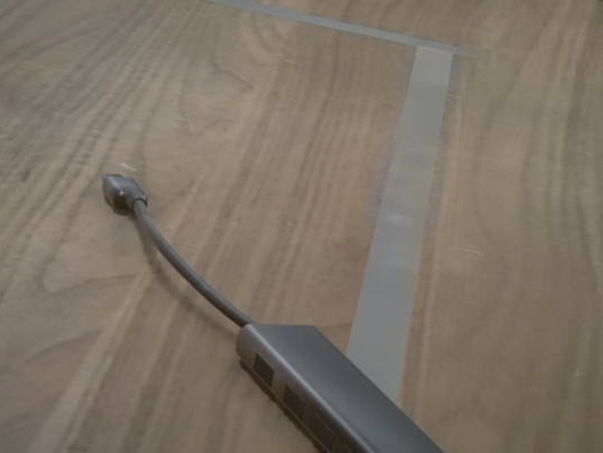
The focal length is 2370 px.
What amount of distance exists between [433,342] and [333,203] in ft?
0.459

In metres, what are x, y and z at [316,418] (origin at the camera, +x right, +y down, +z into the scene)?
(0.004, 0.054, 0.667)

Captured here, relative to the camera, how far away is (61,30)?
3.539 ft

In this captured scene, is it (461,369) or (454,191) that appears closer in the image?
(461,369)

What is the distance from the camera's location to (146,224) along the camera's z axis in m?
0.795

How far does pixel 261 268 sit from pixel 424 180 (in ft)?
0.528

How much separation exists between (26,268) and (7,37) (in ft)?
0.987

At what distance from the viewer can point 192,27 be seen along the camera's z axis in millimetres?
1132

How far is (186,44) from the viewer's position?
109.7 centimetres

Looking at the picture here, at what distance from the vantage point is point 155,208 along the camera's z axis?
0.850 meters

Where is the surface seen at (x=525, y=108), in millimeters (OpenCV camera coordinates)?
(105, -55, 1105)

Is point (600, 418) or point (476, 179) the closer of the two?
point (600, 418)

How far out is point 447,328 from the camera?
0.786m

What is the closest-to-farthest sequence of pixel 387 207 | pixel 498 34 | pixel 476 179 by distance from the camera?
pixel 387 207
pixel 476 179
pixel 498 34

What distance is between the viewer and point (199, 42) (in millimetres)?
1106

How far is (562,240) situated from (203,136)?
0.501 feet

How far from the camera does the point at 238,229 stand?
84.6cm
